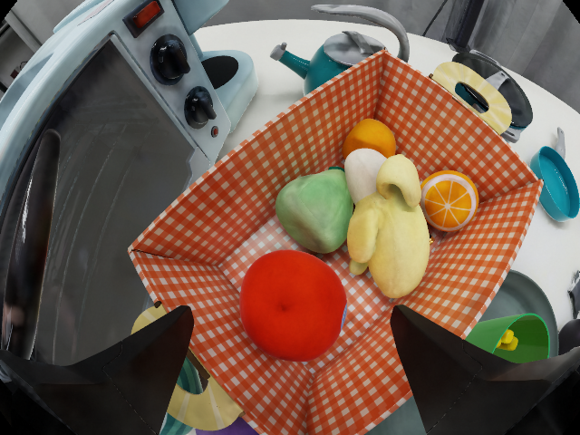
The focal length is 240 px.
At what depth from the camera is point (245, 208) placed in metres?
0.19

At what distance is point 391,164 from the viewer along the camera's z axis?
0.15m

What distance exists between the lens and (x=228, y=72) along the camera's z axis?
25.2cm

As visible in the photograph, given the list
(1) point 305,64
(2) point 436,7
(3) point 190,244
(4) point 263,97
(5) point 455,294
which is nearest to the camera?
(5) point 455,294

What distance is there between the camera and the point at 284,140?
16.5 cm

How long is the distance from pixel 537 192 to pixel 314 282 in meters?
0.18

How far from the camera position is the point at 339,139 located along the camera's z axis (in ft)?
0.69

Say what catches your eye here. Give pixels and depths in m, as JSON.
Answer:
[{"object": "green plush toy", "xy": [314, 196], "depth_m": 0.164}, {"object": "orange slice plush toy", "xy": [452, 207], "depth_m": 0.169}, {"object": "banana plush toy", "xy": [386, 185], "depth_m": 0.151}, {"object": "red toy", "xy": [282, 308], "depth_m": 0.126}, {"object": "teal frying pan", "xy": [547, 169], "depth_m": 0.210}]

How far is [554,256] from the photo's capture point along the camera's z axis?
17.6 centimetres

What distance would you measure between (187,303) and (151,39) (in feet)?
0.56

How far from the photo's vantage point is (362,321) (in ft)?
0.62

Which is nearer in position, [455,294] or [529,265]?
[455,294]

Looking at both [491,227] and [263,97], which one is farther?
[263,97]

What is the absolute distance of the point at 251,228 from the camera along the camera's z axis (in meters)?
0.21

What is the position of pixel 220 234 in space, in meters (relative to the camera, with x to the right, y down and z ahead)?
(-0.055, 0.013, 0.186)

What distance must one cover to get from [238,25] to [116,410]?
55.0 centimetres

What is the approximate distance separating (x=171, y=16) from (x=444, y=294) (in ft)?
0.87

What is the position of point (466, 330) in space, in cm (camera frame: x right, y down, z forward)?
(9.7, 6.2, 9.6)
